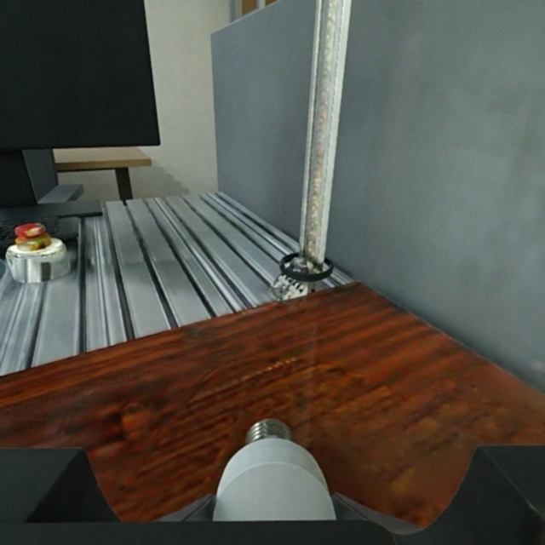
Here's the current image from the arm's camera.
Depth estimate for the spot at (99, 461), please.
It's 8.0 in away.

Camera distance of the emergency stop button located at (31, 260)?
Looks like 15.2 in.

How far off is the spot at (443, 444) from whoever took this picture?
Somewhere near 8.6 in.

